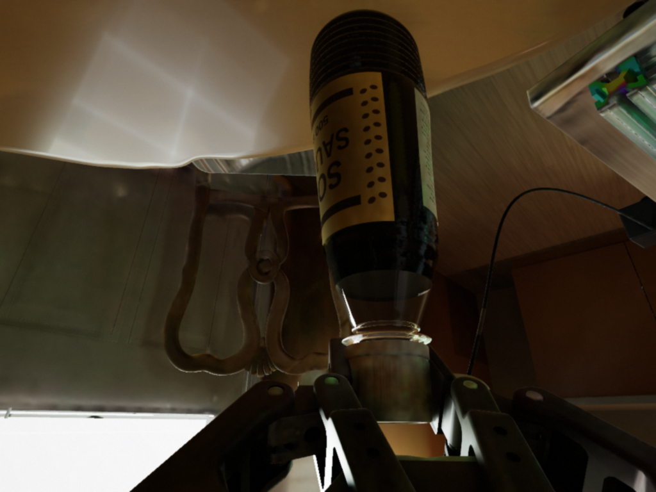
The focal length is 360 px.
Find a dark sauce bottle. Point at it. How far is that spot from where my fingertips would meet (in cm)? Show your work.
Where the fingertips would meet: at (377, 358), depth: about 16.4 cm
Dark sauce bottle: at (380, 215), depth: about 14.3 cm
Ahead = object depth - fingertip depth = 14.3 - 16.4 = -2.1 cm
Right of the fingertips: about -0.1 cm
Down from the fingertips: about -6.4 cm
Distance = sqrt(ahead^2 + right^2 + down^2) = sqrt((-2.1)^2 + (-0.1)^2 + (-6.4)^2) = 6.7 cm
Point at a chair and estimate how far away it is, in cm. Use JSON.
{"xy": [246, 357], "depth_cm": 88.0}
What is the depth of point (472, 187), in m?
1.70
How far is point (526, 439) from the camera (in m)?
0.11
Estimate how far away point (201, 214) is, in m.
0.94
